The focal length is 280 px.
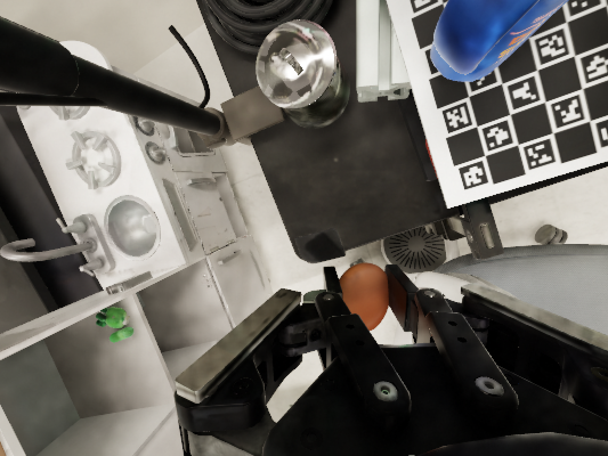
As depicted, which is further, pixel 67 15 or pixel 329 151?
pixel 67 15

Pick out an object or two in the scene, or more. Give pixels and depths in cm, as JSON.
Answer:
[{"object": "curved gray rod", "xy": [8, 249], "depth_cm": 61.1}, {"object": "shiny silver cookware", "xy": [298, 73], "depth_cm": 18.5}]

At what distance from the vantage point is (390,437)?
0.063 m

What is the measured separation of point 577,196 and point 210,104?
4.304ft

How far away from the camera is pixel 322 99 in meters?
0.203

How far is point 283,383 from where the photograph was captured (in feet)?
4.091

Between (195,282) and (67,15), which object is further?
(67,15)

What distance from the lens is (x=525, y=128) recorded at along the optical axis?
0.581ft

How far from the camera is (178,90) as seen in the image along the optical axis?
111.4 cm

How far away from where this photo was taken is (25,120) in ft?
2.395

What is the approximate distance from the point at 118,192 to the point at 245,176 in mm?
482

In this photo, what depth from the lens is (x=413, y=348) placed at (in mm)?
92

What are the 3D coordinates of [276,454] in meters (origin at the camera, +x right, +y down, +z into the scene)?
(-0.006, 0.049, 0.061)

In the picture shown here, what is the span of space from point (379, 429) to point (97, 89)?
185mm

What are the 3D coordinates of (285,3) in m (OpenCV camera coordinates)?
(-0.014, -0.179, 0.224)

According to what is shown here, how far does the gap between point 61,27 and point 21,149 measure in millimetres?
813

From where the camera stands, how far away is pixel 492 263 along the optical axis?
1.527 feet

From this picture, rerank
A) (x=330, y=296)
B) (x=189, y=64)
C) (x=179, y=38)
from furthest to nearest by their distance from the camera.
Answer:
(x=189, y=64)
(x=179, y=38)
(x=330, y=296)
